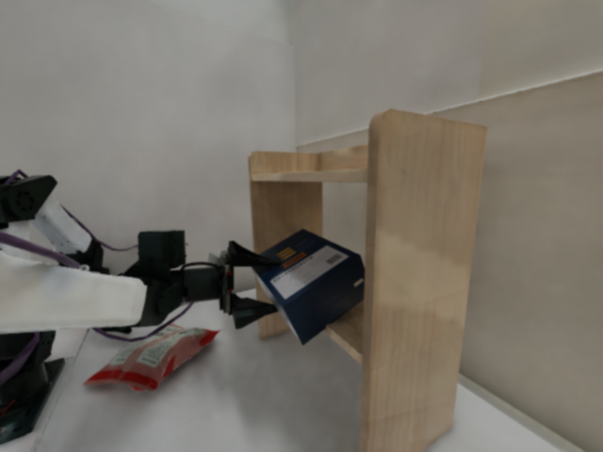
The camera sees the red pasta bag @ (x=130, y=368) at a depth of forty-nine centimetres.
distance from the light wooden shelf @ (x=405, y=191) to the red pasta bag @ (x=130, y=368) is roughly sixty centimetres
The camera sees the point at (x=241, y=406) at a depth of forty-six centimetres.
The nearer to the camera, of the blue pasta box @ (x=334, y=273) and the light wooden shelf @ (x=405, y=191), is the light wooden shelf.
